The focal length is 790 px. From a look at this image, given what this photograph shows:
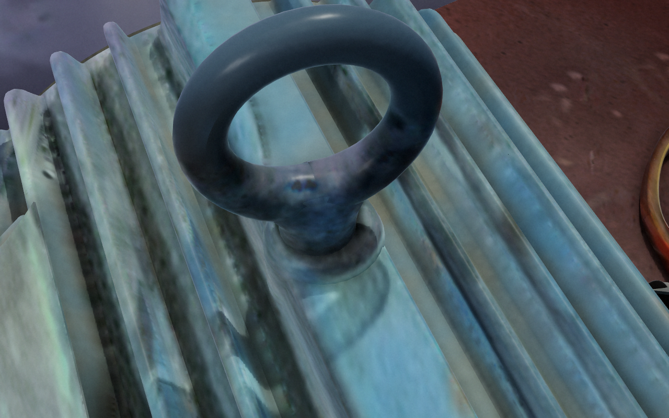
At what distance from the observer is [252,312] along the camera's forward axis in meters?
0.163

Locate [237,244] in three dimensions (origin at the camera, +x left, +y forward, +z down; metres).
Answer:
(0.021, 0.173, 0.008)

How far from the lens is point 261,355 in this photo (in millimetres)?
158

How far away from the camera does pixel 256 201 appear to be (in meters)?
0.134

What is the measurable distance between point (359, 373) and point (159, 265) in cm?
5.9

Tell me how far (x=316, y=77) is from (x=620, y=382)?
4.09 inches

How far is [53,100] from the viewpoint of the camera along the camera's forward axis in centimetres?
21.4

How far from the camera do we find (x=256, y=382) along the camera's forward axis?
15.0 centimetres

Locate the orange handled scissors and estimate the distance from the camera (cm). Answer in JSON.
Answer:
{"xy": [655, 233], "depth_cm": 42.8}

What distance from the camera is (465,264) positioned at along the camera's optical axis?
0.158m

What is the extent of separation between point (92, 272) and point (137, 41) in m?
0.067

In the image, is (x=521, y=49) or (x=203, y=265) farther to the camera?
(x=521, y=49)

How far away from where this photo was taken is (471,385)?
0.154 m

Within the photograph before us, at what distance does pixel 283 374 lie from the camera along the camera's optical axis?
155 mm

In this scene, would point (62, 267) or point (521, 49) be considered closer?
point (62, 267)

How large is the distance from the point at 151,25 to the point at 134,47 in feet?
0.034

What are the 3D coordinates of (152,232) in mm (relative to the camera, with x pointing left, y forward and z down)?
(41, 180, 5)

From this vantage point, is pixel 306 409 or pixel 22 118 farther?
pixel 22 118
